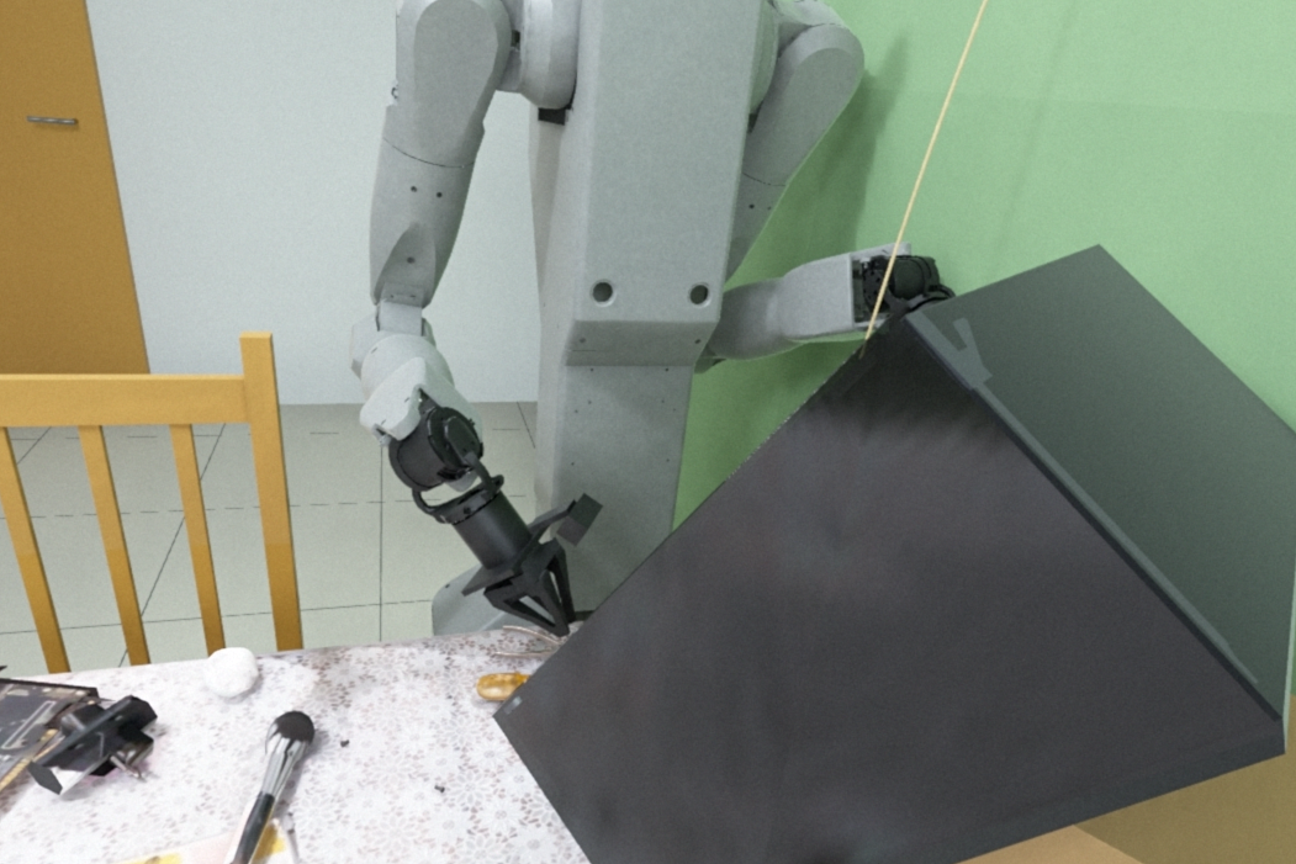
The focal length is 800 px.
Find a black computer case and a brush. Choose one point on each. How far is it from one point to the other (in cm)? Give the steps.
Black computer case: at (1036, 440), depth: about 31.7 cm
Brush: at (285, 730), depth: about 66.0 cm
Difference across the image: about 50.0 cm
Depth difference = 66.0 - 31.7 = 34.3 cm
Distance = sqrt(difference across the image^2 + depth difference^2) = sqrt(50.0^2 + 34.3^2) = 60.6 cm
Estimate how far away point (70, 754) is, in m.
0.61
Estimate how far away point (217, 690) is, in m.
0.71
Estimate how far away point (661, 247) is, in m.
0.92
